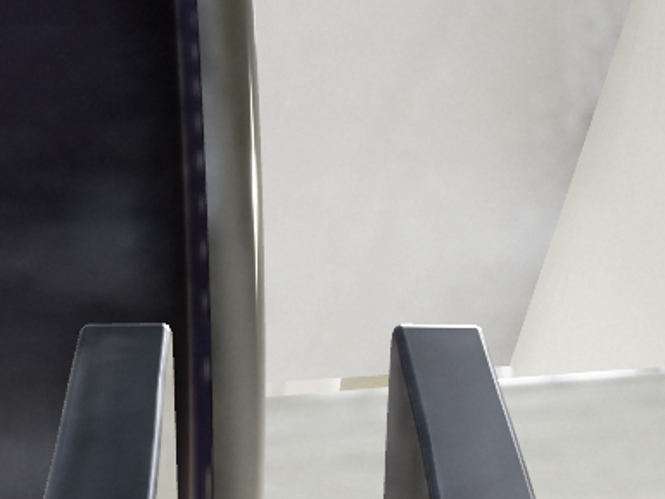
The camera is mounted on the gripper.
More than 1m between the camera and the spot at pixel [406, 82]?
no
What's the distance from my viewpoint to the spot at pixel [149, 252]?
about 0.152m
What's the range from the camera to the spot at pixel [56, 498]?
about 0.098m
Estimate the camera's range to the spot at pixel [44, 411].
about 0.160m
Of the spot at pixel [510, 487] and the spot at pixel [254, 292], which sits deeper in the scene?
the spot at pixel [254, 292]
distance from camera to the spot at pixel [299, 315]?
about 0.655m
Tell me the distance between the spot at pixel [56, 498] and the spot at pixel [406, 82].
about 0.462m
